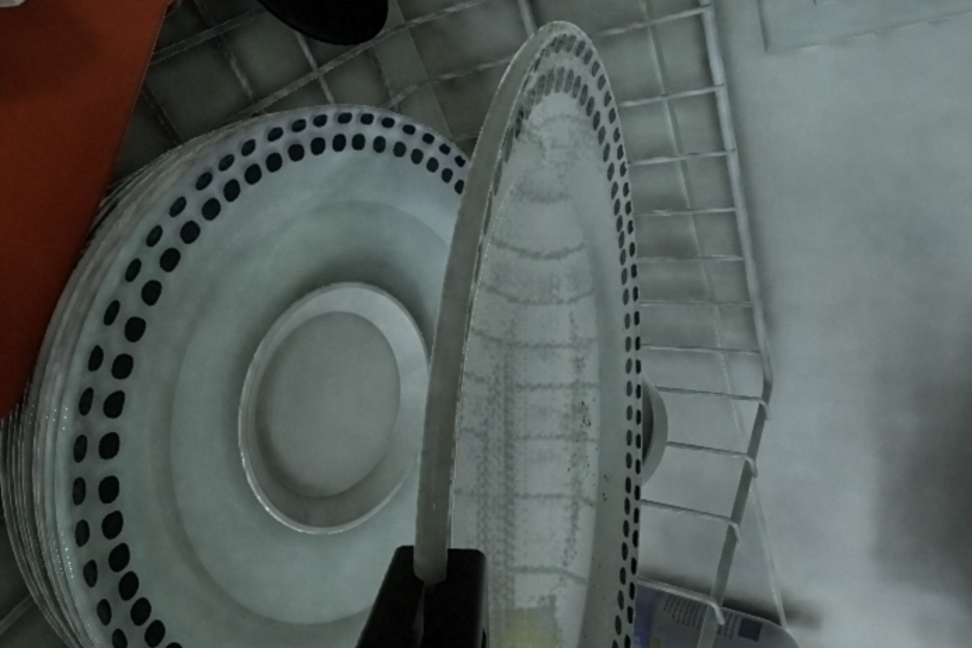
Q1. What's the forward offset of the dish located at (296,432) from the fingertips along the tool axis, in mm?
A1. 157 millimetres.

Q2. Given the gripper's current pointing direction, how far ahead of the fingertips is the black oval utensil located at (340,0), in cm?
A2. 22.0 centimetres.

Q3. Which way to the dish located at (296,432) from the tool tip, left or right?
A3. Left.

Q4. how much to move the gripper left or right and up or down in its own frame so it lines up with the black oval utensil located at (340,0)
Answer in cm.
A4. 7.1 centimetres to the left, 20.0 centimetres up.

